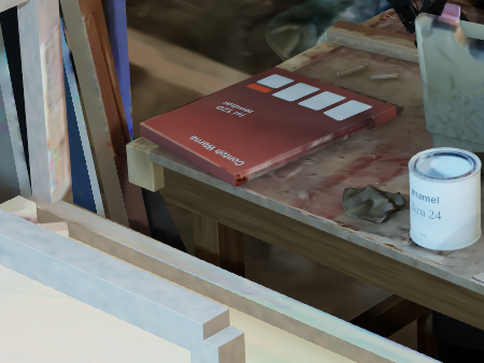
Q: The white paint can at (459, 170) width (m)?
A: 0.1 meters.
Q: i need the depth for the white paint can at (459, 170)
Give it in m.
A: 4.0 meters.
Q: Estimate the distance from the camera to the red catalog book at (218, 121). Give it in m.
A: 4.4 meters.
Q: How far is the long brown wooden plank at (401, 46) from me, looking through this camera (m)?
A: 4.6 meters.
